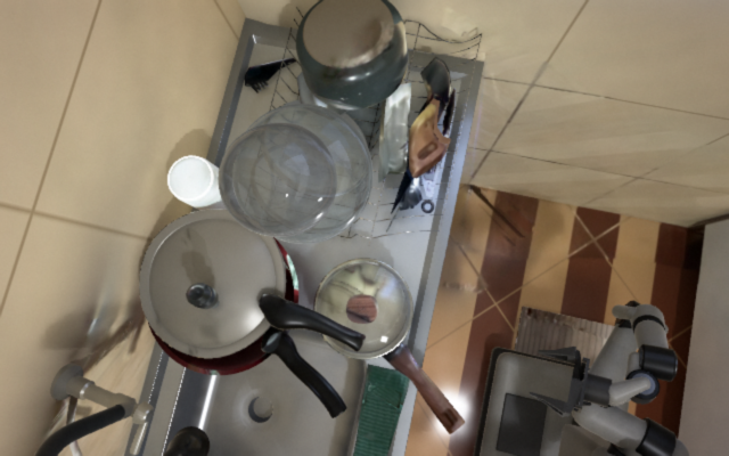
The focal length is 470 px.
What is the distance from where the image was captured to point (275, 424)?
3.395ft

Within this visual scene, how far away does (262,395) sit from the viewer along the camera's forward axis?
3.440 feet

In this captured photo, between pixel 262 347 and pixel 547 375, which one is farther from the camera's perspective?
pixel 547 375

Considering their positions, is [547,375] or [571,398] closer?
[571,398]

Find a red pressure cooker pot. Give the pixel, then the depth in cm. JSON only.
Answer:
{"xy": [220, 365], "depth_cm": 82.3}

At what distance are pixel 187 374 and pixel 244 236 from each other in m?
0.36

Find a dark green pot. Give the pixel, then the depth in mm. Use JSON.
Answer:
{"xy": [344, 66], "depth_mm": 793}

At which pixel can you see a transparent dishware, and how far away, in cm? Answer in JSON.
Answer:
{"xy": [287, 176], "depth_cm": 68.7}

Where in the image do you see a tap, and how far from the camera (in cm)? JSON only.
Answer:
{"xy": [64, 436], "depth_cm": 52.4}

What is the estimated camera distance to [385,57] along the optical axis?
2.612 ft

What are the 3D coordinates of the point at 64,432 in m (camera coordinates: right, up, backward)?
(-0.339, -0.231, -0.528)

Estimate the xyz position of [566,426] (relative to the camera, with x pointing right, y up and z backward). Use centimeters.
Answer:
(61.2, -60.2, -141.7)

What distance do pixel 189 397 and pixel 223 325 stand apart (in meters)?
0.32

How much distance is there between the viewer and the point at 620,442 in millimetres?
1086

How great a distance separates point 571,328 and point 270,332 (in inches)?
58.64

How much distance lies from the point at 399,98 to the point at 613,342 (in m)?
0.83

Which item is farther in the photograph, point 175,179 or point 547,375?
point 547,375

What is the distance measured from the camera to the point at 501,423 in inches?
65.23

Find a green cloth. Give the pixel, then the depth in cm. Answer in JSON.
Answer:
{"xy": [385, 398], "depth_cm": 92.1}

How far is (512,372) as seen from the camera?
1686 mm

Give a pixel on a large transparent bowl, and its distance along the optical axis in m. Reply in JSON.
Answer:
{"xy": [350, 162], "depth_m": 0.789}

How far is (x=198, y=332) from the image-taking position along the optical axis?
0.79m

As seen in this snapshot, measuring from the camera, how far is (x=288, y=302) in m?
0.78
